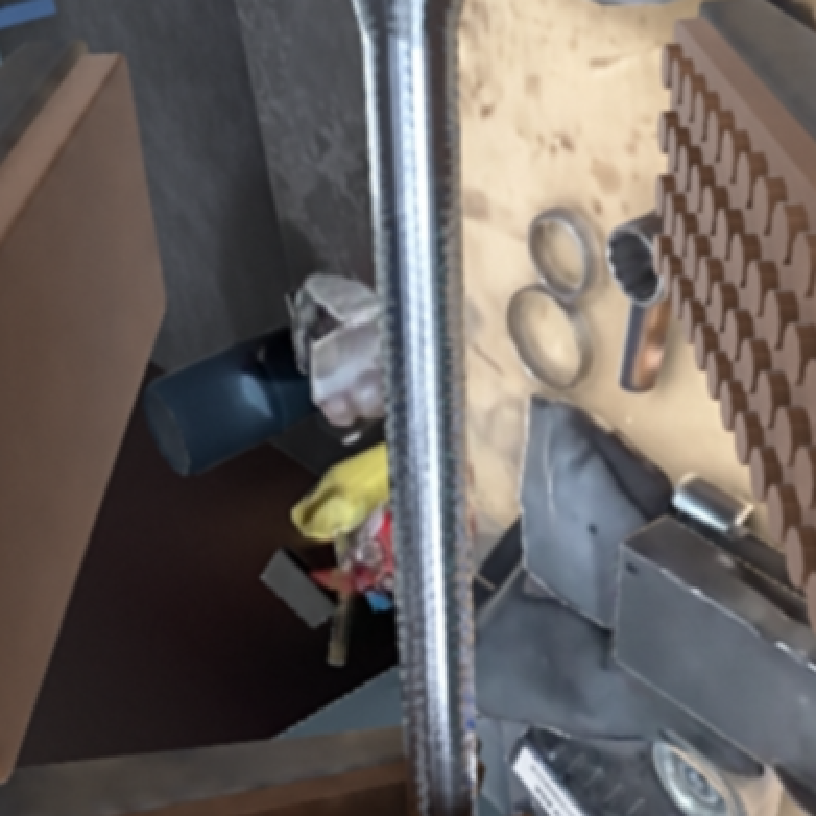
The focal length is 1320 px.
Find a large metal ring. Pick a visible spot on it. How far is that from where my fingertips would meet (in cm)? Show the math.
Where the fingertips would meet: at (400, 167), depth ≈ 10.1 cm
Large metal ring: at (585, 372), depth ≈ 52.6 cm
Ahead = object depth − fingertip depth = 52.6 − 10.1 = 42.5 cm
Right of the fingertips ≈ 7.1 cm
Down from the fingertips ≈ -1.1 cm
Straight-line distance = √(ahead² + right² + down²) = √(42.5² + 7.1² + (-1.1)²) = 43.1 cm
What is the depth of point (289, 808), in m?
0.131
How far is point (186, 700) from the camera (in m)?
2.031
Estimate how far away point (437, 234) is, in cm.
10.1
